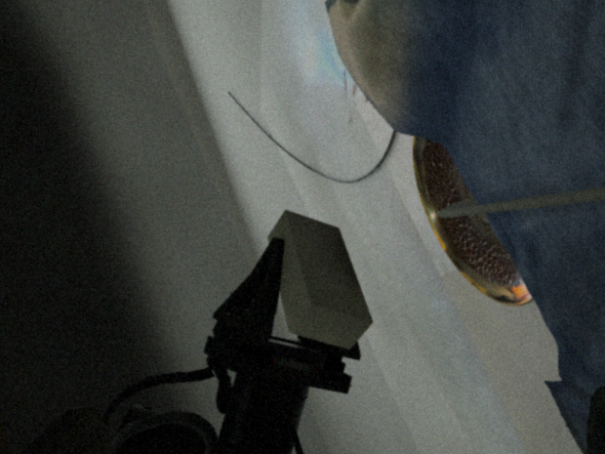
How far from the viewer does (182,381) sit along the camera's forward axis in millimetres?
515

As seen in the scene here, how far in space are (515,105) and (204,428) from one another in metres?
0.292

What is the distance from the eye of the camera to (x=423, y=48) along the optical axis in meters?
0.333

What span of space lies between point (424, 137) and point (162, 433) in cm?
28.4

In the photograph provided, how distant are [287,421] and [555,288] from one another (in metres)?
0.200

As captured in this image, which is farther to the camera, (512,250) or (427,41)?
(512,250)

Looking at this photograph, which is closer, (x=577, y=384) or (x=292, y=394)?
(x=577, y=384)

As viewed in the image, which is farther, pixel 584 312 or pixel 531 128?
pixel 584 312

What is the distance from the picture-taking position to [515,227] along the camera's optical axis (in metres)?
0.327

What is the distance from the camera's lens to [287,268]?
40.1 centimetres

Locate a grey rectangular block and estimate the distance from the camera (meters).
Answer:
[309, 301], 0.359 meters

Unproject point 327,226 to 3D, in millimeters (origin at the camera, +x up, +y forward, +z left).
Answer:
(1, 452, -21)

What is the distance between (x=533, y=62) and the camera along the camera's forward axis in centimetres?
25.9

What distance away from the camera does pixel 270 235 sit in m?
0.444

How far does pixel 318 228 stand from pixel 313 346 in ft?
0.312

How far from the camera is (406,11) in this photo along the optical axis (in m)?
0.324

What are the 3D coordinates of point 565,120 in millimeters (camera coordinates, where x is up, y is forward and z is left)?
(50, 257, -123)

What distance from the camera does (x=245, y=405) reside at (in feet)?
1.307
